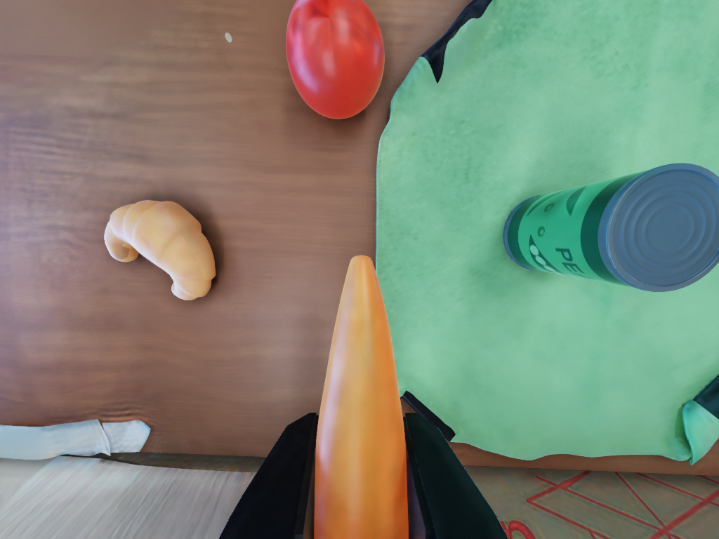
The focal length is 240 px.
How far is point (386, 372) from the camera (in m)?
0.064
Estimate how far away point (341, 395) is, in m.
0.062
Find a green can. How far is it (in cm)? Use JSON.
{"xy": [649, 230], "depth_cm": 8.3}
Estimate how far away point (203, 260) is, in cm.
13.2
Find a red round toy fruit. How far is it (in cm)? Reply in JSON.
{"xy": [347, 57], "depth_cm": 9.5}
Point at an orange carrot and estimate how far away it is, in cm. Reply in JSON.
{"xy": [370, 441], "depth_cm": 6.0}
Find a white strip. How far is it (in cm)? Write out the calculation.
Position in the image: (42, 437)
Opposite edges: (74, 422), (76, 454)
Apparent size = √((76 - 74)² + (454 - 422)²) = 32 px
Real size ≈ 2.3 cm
Distance from the camera = focal length · real size / apparent size = 240 · 2.3 / 32 = 17.2 cm
